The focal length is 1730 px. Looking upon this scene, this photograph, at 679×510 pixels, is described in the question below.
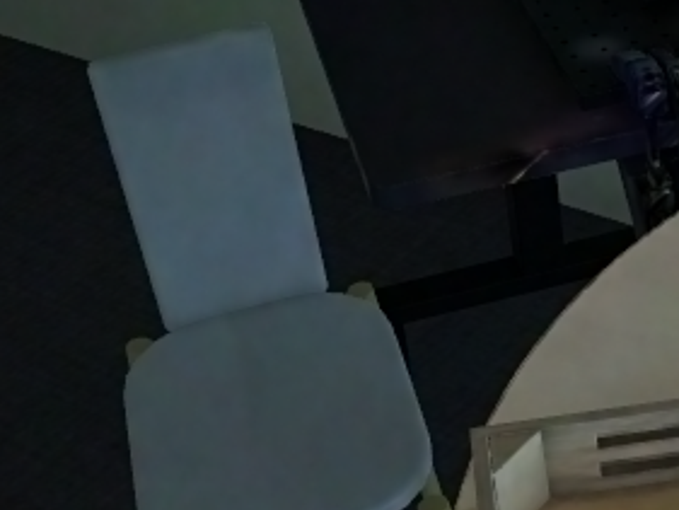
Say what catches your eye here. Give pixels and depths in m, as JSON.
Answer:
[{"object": "white chair", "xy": [337, 421], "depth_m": 1.945}]

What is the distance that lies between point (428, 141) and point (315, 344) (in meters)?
0.784

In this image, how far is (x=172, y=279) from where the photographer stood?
2.115 metres

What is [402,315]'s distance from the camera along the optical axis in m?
2.600

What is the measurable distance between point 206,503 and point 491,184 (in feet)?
2.351

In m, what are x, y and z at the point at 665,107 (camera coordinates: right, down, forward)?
(0.237, -0.108, 1.251)

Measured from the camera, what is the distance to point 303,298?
7.058 ft

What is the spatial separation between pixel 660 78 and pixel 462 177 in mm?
162

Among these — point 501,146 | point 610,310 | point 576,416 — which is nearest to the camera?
point 576,416

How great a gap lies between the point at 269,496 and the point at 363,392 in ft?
0.607

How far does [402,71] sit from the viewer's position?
1.412m

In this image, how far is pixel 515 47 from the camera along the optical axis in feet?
4.644

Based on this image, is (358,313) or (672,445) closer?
(672,445)

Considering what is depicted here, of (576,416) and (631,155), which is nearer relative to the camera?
(576,416)

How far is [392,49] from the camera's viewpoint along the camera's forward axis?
144.4 centimetres

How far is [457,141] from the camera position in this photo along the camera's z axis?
131.0cm

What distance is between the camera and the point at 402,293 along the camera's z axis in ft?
8.589

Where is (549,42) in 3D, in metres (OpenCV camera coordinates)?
(0.169, -0.171, 1.387)
